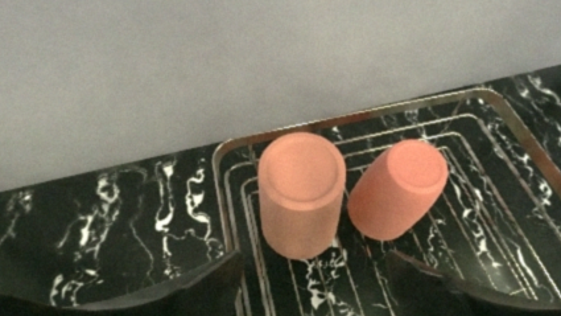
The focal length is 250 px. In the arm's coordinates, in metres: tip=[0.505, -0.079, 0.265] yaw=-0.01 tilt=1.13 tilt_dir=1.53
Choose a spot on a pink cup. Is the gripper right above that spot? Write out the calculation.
Pink cup: pixel (298, 189)
Going straight down, the gripper lands at: (306, 274)
Error right in the image ~ -0.010 m
Error up in the image ~ 0.040 m
Image right, in the arm's axes = (cos(yaw), sin(yaw)) = (cos(-0.01), sin(-0.01)) = (1.000, -0.010)
Image up, in the arm's axes = (-sin(yaw), cos(yaw)) = (0.010, 1.000)
Move = error right * image right + error up * image up = -0.010 * (1.000, -0.010) + 0.040 * (0.010, 1.000) = (-0.010, 0.040) m
New position = tip + move = (0.505, -0.079) + (-0.010, 0.040) = (0.495, -0.039) m
Distance to move = sqrt((-0.010)**2 + 0.040**2) = 0.041 m
Lined up (within 0.02 m)? 0.041 >= 0.02, so no
